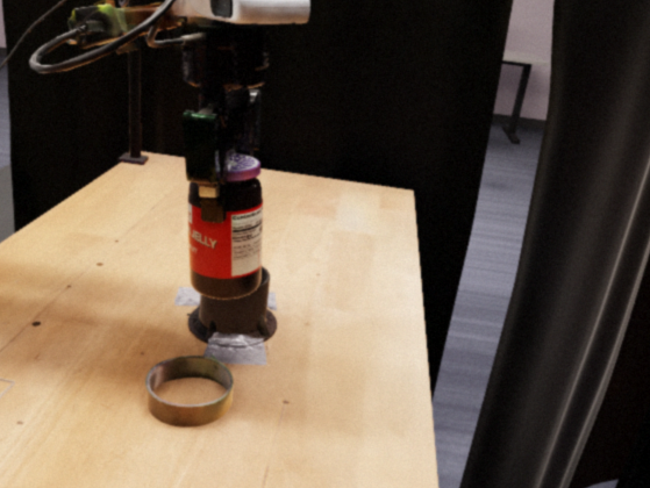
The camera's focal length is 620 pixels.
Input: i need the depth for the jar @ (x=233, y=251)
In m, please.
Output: 0.588 m.
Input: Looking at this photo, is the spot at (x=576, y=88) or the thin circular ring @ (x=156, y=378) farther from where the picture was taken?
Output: The spot at (x=576, y=88).
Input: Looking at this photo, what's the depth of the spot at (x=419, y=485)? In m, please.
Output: 0.537 m.
